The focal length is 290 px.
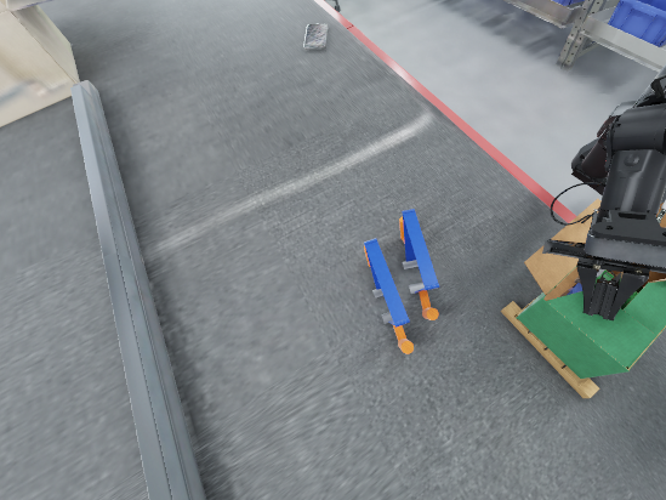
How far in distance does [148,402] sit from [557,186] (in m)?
1.999

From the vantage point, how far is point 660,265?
222 mm

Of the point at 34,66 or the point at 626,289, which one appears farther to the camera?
the point at 34,66

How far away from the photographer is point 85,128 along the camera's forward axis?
3.125ft

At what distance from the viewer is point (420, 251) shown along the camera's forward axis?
0.484 metres

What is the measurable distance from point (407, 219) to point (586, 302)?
1.013 ft

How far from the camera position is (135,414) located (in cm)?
52.1

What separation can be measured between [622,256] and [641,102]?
0.189 meters

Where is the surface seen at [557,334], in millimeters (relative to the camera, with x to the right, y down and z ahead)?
(379, 140, 400)

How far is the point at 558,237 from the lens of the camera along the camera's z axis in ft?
1.365

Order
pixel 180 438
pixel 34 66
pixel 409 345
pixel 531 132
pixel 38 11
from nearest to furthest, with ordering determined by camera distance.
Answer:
pixel 409 345
pixel 180 438
pixel 34 66
pixel 38 11
pixel 531 132

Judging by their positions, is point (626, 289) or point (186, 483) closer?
point (626, 289)

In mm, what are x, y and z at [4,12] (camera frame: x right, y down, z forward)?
(-867, -652, 1034)

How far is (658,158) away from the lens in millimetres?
251

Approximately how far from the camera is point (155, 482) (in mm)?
463

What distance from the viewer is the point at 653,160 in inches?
9.95

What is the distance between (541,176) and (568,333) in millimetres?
1588
